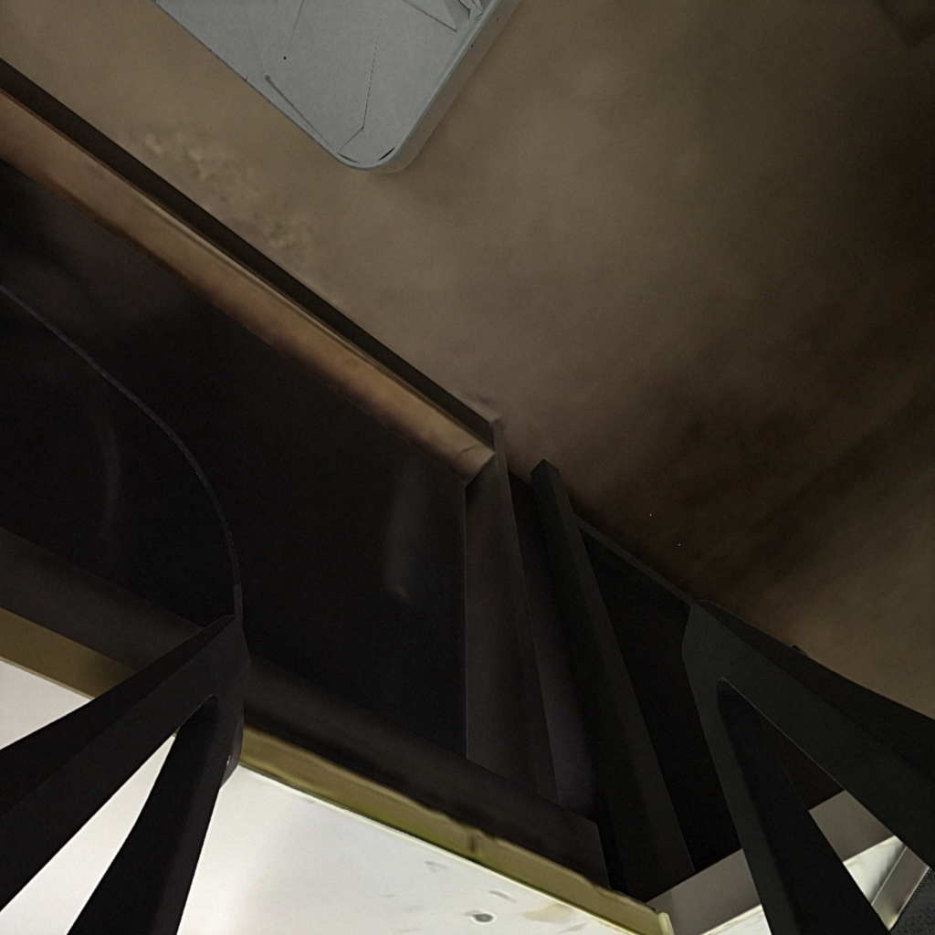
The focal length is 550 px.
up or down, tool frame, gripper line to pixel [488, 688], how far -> 13.1 inches down.
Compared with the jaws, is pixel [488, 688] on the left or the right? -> Right.
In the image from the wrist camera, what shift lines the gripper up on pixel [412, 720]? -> 1.5 inches left, 11.4 inches down.
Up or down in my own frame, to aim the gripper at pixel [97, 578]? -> Down.
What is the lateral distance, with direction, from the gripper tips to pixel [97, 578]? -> 6.7 inches left.
